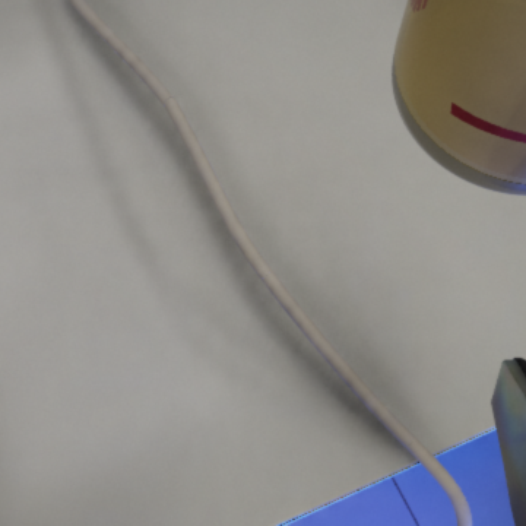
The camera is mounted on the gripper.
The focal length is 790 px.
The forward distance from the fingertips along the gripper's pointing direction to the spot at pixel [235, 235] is 73 millimeters.
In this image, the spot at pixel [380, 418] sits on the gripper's right.
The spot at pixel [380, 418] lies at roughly 187 millimeters from the camera.
